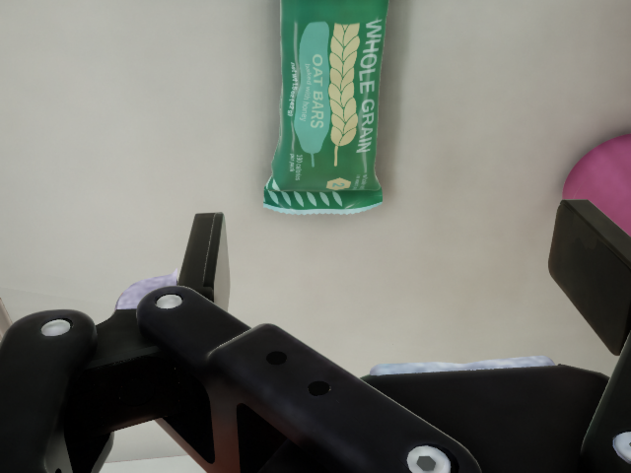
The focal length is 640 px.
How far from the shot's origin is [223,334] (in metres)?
0.103

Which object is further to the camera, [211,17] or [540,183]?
[540,183]

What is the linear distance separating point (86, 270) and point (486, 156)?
210mm

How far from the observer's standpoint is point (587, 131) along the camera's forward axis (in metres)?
0.305

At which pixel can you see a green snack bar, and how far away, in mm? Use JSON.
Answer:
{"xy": [320, 53], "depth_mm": 238}

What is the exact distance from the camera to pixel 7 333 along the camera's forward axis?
104mm

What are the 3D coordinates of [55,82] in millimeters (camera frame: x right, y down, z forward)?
(-106, -63, 259)

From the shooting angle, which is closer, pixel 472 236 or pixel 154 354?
pixel 154 354

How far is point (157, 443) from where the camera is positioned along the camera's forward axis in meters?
0.444

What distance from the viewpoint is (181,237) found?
0.322m

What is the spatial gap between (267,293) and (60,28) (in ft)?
0.567

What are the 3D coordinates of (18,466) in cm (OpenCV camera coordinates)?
(-3.7, 2.8, 7.8)

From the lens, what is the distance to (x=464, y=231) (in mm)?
340

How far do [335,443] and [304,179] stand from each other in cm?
21.1

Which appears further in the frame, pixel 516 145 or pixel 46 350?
pixel 516 145

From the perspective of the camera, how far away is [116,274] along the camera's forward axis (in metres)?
0.333

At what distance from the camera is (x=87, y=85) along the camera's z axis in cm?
26.2
